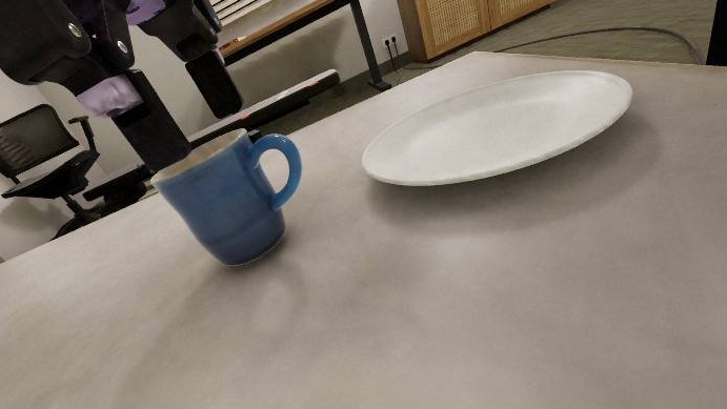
In this photo, of the blue cup at [233, 193] and the white plate at [512, 120], the one closer to the camera is the blue cup.
The z-distance from the camera to pixel [412, 227] is 6.7 inches.
The camera sees pixel [52, 62] at a depth of 3.6 inches.
Pixel [288, 186] sits 7.2 inches from the camera.
Between pixel [282, 111] and pixel [472, 62], the one lying at greater depth is pixel [282, 111].
From the viewpoint, pixel [496, 74] is farther than pixel [488, 282] by approximately 8.8 inches.
